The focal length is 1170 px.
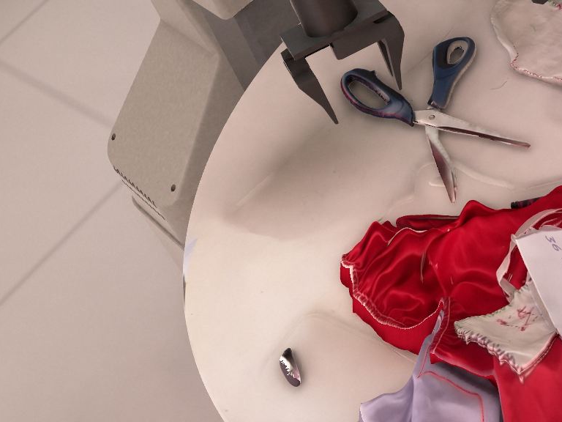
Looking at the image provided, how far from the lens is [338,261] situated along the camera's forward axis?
1165 mm

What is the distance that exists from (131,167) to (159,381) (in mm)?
399

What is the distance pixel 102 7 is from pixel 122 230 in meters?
0.716

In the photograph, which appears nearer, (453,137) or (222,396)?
(222,396)

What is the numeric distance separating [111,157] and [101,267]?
1.352ft

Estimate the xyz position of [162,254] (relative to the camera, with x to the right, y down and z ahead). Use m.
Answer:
(-0.219, 0.081, 2.173)

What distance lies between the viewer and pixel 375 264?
1.121 m

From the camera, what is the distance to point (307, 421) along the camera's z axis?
106.2cm

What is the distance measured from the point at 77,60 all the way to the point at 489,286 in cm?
177.7

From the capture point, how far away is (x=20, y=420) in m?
2.043

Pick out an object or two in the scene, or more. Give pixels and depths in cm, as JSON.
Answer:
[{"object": "blue handled scissors", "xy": [431, 119], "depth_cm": 123.1}, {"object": "long white cloth", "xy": [558, 56], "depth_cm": 123.0}, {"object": "white fabric scrap", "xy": [520, 331], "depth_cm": 96.3}]

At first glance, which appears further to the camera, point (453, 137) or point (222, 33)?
point (222, 33)

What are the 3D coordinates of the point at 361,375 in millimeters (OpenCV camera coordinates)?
(74, 150, 1072)

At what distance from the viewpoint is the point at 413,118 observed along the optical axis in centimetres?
124.1

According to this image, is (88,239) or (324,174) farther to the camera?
(88,239)

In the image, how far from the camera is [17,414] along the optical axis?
2.055 metres

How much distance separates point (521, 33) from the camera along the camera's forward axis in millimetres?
1271

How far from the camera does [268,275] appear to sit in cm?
118.6
